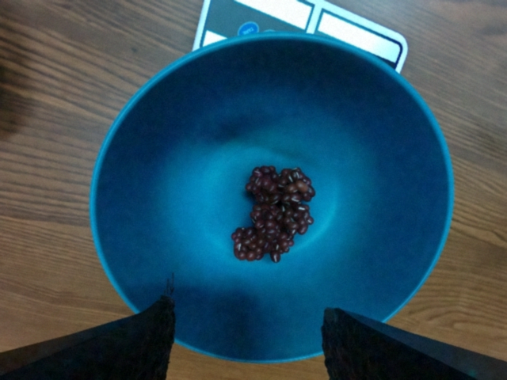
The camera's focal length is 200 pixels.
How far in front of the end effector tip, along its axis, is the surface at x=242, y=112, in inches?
2.3 inches more.

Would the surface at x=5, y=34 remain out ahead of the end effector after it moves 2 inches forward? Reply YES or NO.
YES

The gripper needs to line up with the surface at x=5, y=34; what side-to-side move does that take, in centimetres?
Maybe 18.8 centimetres left.

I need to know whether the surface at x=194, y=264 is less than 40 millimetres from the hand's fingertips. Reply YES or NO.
NO

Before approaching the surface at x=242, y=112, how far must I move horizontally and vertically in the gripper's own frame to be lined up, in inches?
Shift 0.2 inches left and 3.9 inches up.

